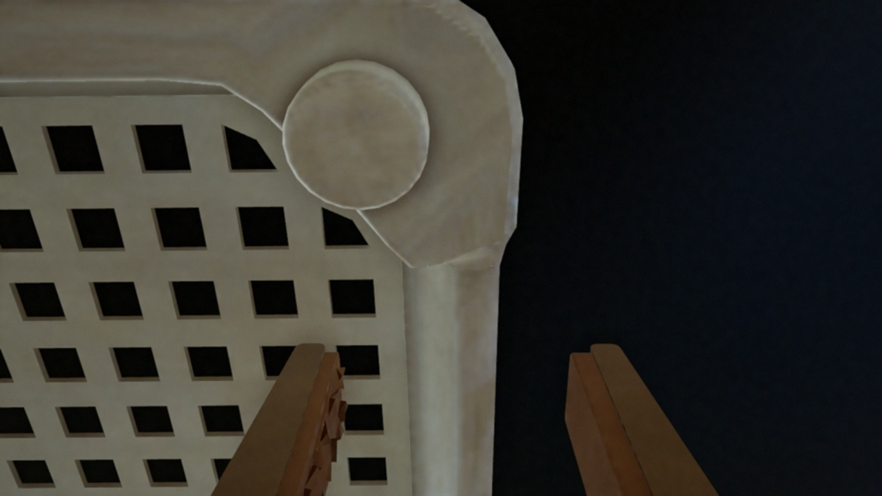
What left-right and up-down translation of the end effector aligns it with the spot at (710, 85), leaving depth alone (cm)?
3.9 centimeters to the right and 4.2 centimeters up
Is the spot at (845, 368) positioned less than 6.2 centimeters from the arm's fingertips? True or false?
false
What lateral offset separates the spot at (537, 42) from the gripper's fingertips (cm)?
1.2 centimeters to the right
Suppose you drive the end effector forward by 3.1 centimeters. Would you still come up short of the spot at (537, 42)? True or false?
false
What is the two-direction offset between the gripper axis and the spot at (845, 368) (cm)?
7.5 centimeters to the right and 1.2 centimeters down
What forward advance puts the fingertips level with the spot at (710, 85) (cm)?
1.8 centimeters
